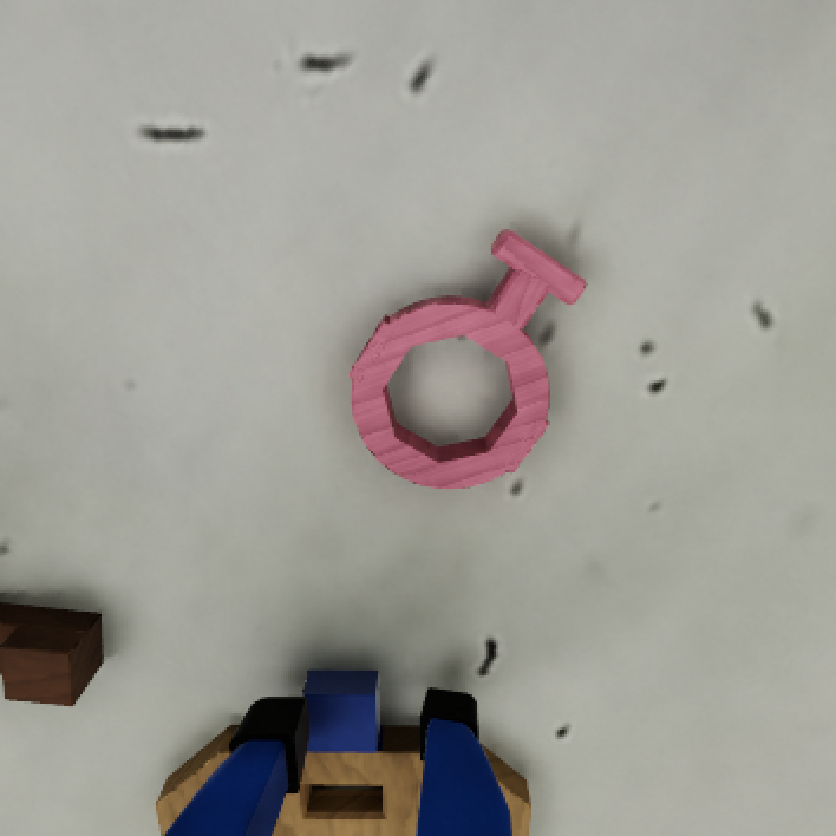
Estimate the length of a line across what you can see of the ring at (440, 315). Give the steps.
Actual span ≈ 4.8 cm
Edge pixels: (397, 474), (544, 253)
Span in the image = √((544 - 397)² + (474 - 253)²) = 265 px
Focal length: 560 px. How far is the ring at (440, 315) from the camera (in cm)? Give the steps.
Distance from the camera = focal length · actual span / span in the image = 560 · 4.8 / 265 = 10.1 cm
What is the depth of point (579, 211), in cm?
9.9
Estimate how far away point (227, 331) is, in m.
0.105
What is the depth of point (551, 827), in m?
0.145
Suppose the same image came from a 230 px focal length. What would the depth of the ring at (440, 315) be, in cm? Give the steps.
Distance from the camera = focal length · actual span / span in the image = 230 · 4.8 / 265 = 4.2 cm
